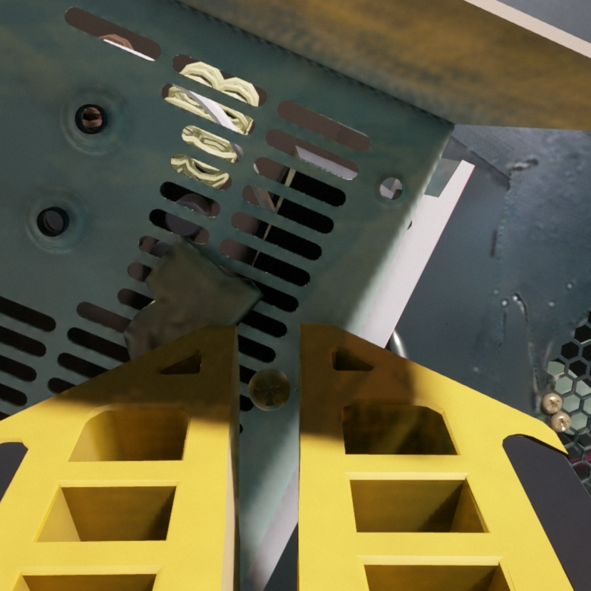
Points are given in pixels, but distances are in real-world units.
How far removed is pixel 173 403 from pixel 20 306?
0.477 feet

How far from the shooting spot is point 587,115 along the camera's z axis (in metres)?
0.064

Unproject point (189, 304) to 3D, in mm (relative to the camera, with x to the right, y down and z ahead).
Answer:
(-18, 1, 131)

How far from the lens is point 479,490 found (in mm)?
69

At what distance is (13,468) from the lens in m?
0.072

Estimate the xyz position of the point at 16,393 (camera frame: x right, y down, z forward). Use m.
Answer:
(-0.079, 0.028, 0.219)

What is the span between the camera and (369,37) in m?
0.073

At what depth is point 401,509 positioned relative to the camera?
7.5 cm

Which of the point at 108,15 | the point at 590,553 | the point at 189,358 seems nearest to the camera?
the point at 590,553

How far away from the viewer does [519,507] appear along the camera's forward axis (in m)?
0.067

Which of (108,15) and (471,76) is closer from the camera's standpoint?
(471,76)

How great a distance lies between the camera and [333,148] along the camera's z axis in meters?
0.128

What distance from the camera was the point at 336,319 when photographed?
0.442 feet

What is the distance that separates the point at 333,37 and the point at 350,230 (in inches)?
1.97

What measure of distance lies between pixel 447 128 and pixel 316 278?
3.3 centimetres

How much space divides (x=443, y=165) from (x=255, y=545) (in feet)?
0.266

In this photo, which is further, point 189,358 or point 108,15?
point 108,15
